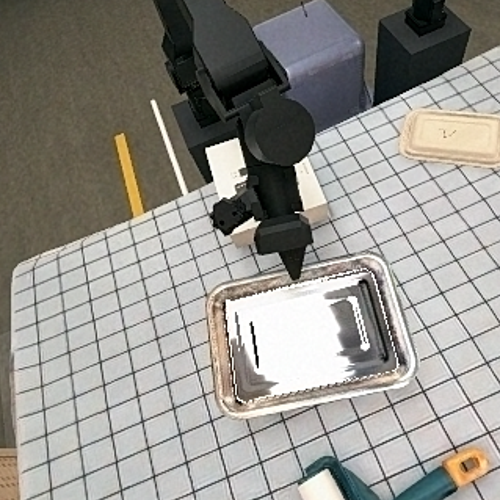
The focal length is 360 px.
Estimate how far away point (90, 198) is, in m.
1.725
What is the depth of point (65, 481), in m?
0.506
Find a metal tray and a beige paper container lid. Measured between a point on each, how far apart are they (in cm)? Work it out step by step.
Metal tray: at (348, 323), depth ≈ 48.0 cm
Beige paper container lid: at (439, 146), depth ≈ 63.7 cm
Gap across the image ≈ 34.7 cm
Depth gap = 63.7 - 48.0 = 15.7 cm
Straight-line distance = √(gap across the image² + depth gap²) = √(34.7² + 15.7²) = 38.1 cm
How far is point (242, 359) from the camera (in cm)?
48.0
